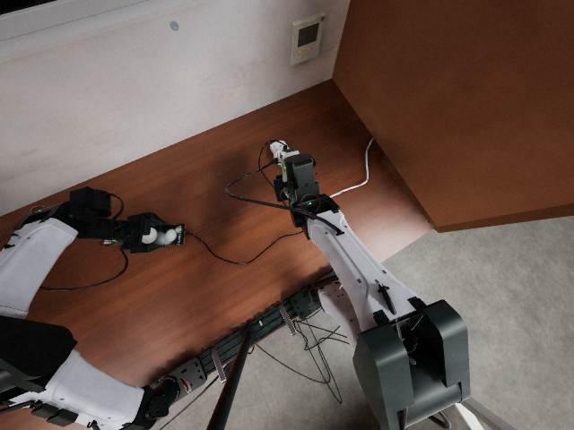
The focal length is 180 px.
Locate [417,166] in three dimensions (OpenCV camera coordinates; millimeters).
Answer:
(470, -176, 630)

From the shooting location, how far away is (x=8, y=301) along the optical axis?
246 millimetres

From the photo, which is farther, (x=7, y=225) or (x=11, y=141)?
(x=7, y=225)

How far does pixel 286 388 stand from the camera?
1136mm

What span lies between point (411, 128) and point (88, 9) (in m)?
0.884

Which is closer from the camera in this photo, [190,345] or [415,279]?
[190,345]

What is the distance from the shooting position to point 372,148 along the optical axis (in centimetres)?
75.1

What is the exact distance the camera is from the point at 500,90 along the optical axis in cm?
37.2

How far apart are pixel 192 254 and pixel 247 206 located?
254mm

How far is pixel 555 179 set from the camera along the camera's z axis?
35.7 centimetres

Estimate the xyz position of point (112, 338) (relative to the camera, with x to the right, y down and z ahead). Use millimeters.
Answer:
(-539, 381, 540)

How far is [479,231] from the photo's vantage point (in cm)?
145.8

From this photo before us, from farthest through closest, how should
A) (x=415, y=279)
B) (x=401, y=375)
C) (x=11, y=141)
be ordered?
(x=415, y=279), (x=11, y=141), (x=401, y=375)

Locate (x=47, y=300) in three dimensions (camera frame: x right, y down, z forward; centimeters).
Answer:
(-76.3, 27.3, 55.8)

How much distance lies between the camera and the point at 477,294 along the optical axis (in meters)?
1.332

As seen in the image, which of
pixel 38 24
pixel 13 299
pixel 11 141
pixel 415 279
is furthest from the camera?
pixel 415 279

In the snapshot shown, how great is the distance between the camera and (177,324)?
556mm

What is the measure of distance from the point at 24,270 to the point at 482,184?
98.0 cm

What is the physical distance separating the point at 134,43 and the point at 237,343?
84.7cm

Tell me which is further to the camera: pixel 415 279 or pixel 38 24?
pixel 415 279

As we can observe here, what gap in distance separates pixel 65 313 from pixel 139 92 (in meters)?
0.719

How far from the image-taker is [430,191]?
0.629 metres

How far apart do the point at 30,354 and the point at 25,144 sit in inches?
23.17
